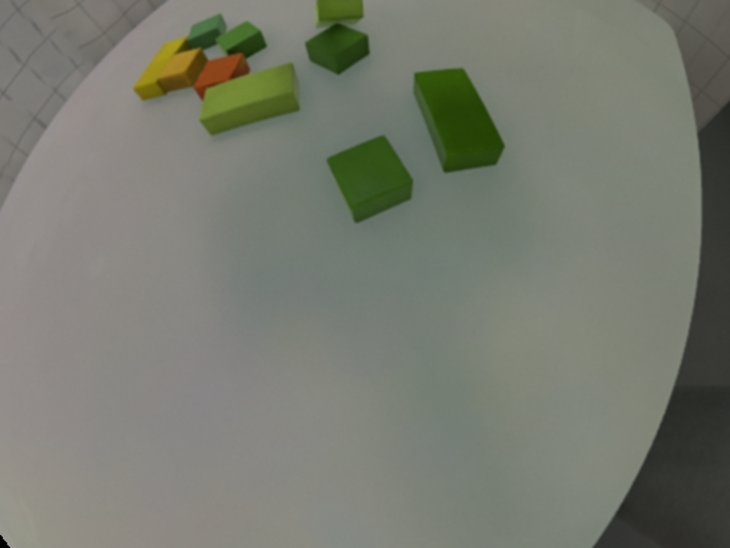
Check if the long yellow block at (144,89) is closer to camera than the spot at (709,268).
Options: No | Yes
Yes

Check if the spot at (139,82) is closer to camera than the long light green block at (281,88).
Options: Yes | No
No

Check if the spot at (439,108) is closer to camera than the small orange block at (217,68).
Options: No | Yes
Yes

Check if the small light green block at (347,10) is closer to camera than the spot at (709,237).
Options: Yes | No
Yes

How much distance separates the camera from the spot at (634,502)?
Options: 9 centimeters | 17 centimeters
17 centimeters

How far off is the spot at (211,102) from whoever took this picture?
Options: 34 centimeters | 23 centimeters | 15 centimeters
15 centimeters

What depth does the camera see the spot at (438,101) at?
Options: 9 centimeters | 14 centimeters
14 centimeters

